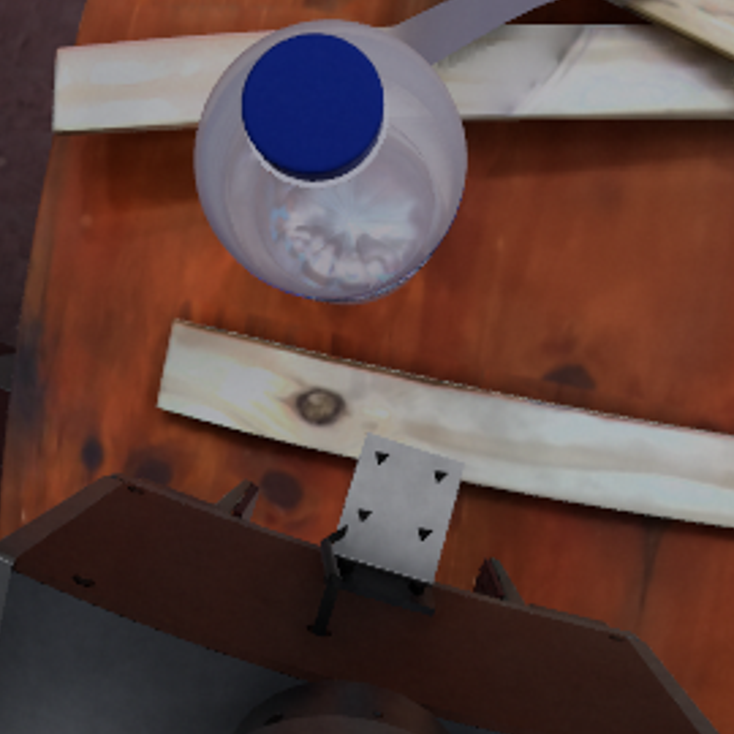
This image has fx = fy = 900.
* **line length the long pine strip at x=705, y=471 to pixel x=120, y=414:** 30.2cm
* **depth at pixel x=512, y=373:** 45.1cm
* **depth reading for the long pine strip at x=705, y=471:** 44.4cm
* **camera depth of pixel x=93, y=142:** 44.5cm
